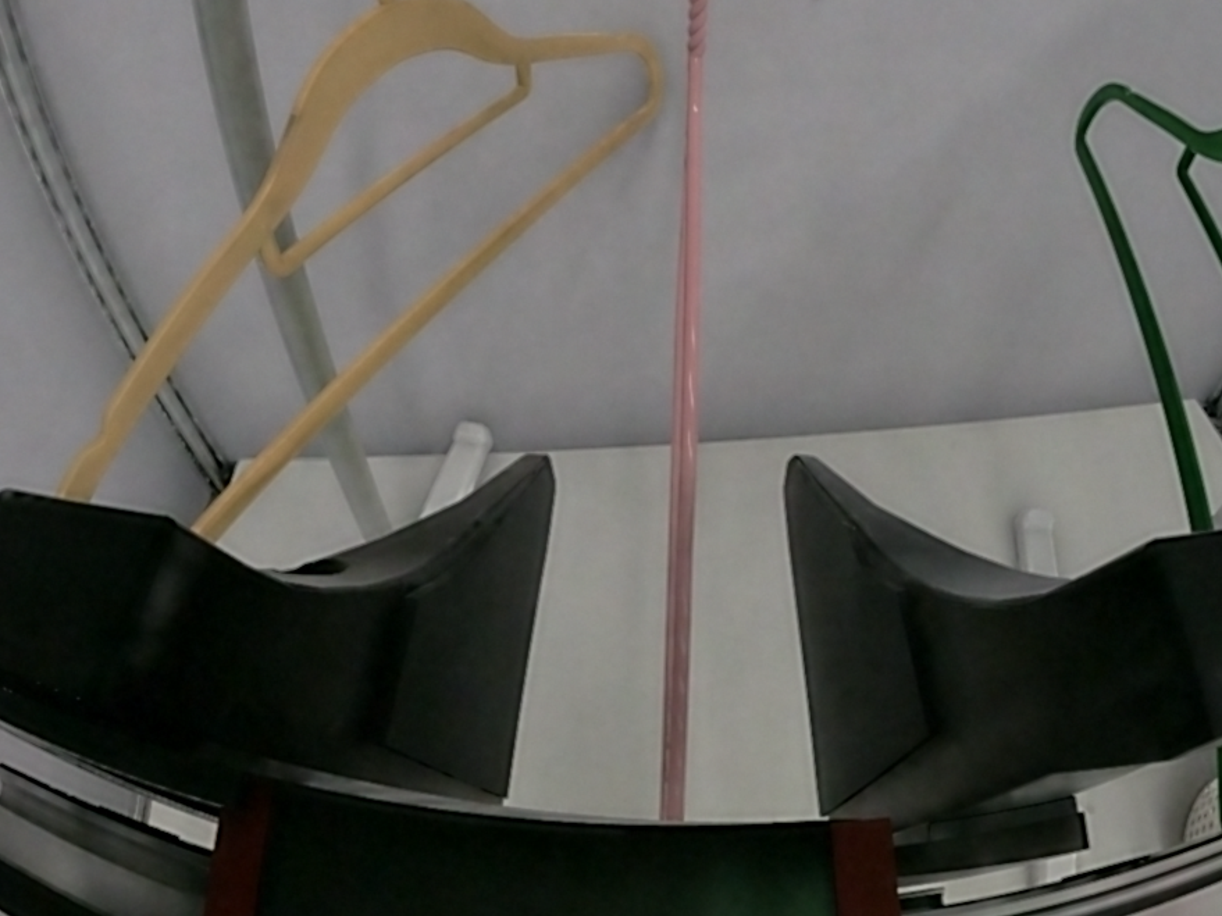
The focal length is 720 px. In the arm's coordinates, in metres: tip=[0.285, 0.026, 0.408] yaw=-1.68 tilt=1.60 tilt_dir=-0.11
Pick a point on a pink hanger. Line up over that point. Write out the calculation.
Pink hanger: pixel (684, 513)
Where the gripper would land: (654, 803)
Offset right in the image ≈ 0.005 m
Offset up in the image ≈ 0.006 m
Image right, in the arm's axes = (cos(yaw), sin(yaw)) = (cos(-1.68), sin(-1.68)) = (-0.109, -0.994)
Image up, in the arm's axes = (-sin(yaw), cos(yaw)) = (0.994, -0.109)
Move = offset right × image right + offset up × image up = 0.005 × (-0.109, -0.994) + 0.006 × (0.994, -0.109) = (0.005, -0.006) m
New position = tip + move = (0.285, 0.026) + (0.005, -0.006) = (0.290, 0.020) m
Distance to move = √(0.005² + (-0.006)²) = 0.008 m
Already lined up (within 0.02 m)? 0.008 < 0.02, so yes
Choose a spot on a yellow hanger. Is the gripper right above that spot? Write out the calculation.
Yellow hanger: pixel (396, 17)
Where the gripper would land: (654, 803)
Offset right in the image ≈ -0.096 m
Offset up in the image ≈ 0.147 m
Image right, in the arm's axes = (cos(yaw), sin(yaw)) = (cos(-1.68), sin(-1.68)) = (-0.109, -0.994)
Image up, in the arm's axes = (-sin(yaw), cos(yaw)) = (0.994, -0.109)
Move = offset right × image right + offset up × image up = -0.096 × (-0.109, -0.994) + 0.147 × (0.994, -0.109) = (0.157, 0.079) m
New position = tip + move = (0.285, 0.026) + (0.157, 0.079) = (0.442, 0.105) m
Distance to move = √(0.157² + 0.079²) = 0.176 m
Lined up (within 0.02 m)? 0.176 ≥ 0.02, so no
